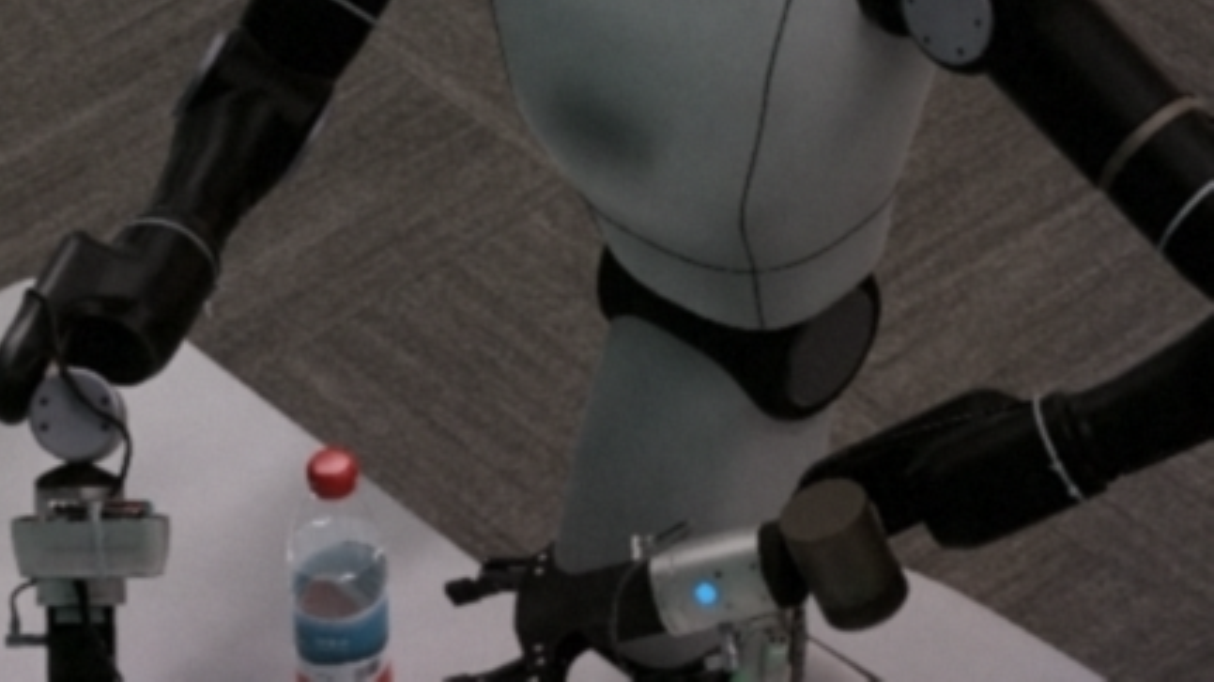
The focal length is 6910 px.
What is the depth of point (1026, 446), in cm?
426.2
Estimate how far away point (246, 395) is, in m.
4.763
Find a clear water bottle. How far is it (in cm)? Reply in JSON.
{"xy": [359, 596], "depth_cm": 440.2}
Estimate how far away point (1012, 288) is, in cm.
596.7
